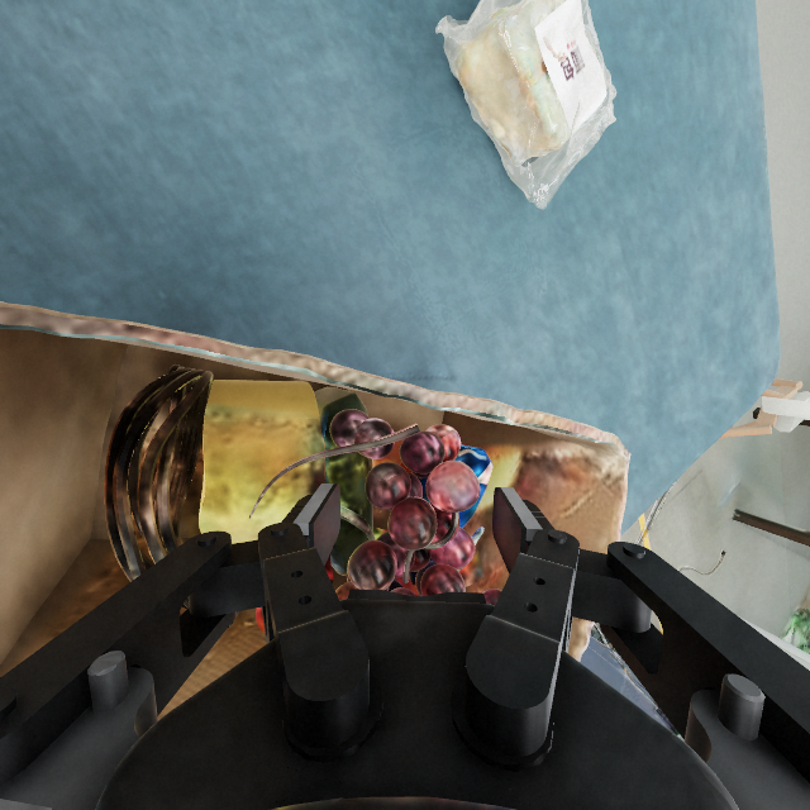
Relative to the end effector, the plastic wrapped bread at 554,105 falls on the right.
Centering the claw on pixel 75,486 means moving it 164 millimetres to the left and 0 millimetres up.
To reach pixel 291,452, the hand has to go left.
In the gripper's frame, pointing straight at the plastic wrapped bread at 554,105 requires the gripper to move up.
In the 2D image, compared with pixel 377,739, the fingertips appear higher.
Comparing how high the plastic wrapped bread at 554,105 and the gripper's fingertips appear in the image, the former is higher.
